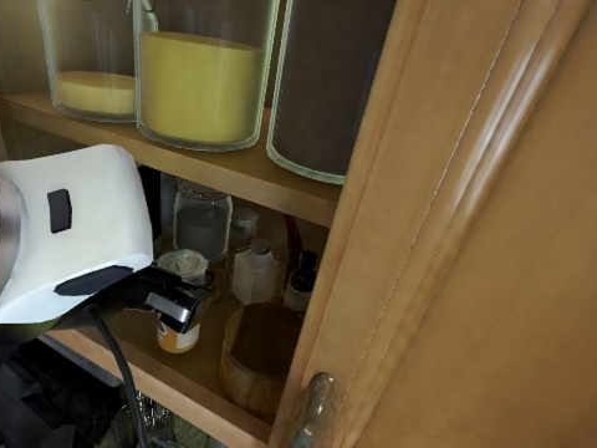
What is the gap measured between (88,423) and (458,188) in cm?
97.2

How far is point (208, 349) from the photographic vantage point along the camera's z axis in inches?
15.13

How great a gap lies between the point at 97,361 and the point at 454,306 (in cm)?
39.2

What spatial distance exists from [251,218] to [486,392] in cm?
34.8

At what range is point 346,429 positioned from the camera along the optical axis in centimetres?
22.8

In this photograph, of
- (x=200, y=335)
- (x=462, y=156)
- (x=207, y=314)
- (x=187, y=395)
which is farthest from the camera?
(x=207, y=314)

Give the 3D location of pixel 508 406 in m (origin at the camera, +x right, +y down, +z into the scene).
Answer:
(0.109, 0.097, 0.187)

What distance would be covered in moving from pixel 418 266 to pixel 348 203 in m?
0.044

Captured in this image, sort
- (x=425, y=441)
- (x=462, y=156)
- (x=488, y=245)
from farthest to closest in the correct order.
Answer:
(x=425, y=441) → (x=488, y=245) → (x=462, y=156)

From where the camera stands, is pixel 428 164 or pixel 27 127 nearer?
pixel 428 164

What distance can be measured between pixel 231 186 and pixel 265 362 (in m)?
0.176

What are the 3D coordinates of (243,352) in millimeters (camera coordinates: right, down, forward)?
(-56, 126, 314)

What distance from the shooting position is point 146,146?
255mm

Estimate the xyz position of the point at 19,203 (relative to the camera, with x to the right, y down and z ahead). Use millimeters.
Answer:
(-126, -9, 132)

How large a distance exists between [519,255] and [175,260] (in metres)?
0.278

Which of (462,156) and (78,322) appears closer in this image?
(462,156)

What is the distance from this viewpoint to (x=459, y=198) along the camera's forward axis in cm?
14.5

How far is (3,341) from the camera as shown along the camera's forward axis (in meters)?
0.140

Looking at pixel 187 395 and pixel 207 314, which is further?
pixel 207 314

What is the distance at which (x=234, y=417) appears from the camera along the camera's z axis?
0.318 meters

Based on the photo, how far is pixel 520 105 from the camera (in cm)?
12.8

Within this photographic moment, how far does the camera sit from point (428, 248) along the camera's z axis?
157 millimetres

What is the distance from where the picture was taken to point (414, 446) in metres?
0.222
